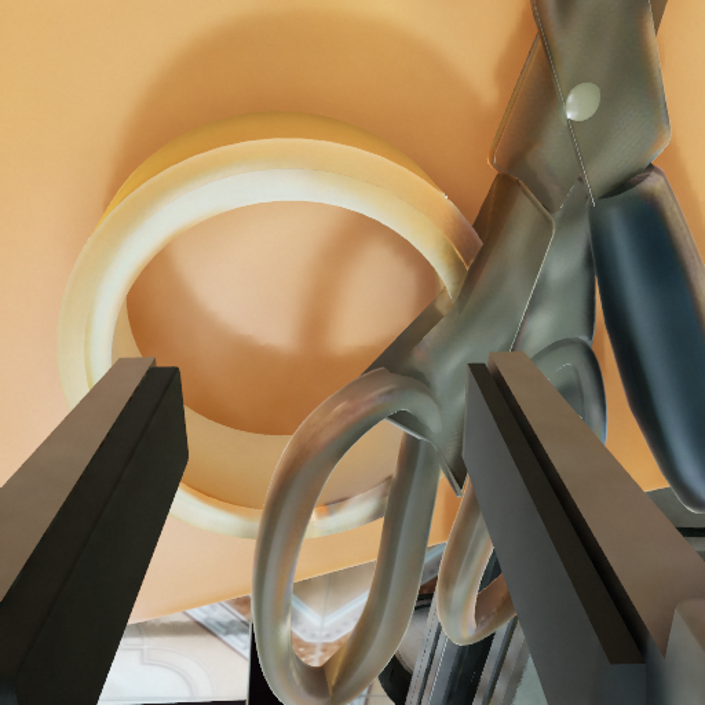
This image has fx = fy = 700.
I'd like the distance from the camera to pixel x=277, y=298. Measure in m. A rough figure will do. 0.17
Estimate the distance between the camera and pixel x=267, y=333. Measure in m. A rough figure will do. 0.17
How much is the distance from the scissors near x=521, y=295 to the tape roll near x=153, y=211 (m)? A rough figure will do. 0.07
